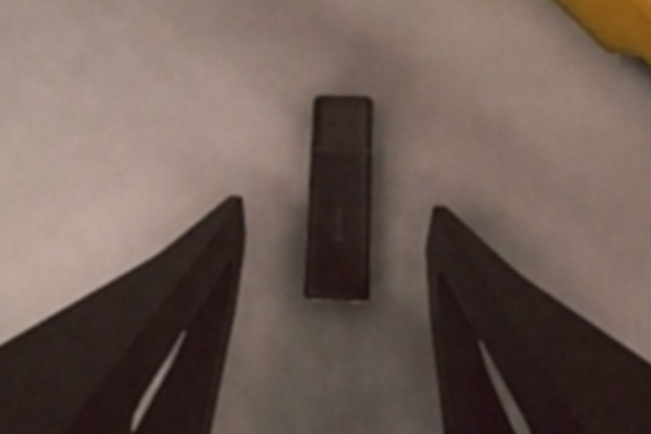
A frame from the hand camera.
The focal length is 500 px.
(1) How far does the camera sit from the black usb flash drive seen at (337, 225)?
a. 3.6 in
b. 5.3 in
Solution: b
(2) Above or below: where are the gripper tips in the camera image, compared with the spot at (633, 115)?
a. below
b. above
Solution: a
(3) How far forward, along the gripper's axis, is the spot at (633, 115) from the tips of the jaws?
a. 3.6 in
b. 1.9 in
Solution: b
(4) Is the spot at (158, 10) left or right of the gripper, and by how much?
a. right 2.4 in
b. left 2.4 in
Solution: b
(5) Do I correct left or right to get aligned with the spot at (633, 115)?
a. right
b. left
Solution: a
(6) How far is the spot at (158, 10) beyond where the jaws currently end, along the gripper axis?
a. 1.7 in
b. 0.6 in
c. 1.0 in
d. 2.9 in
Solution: d
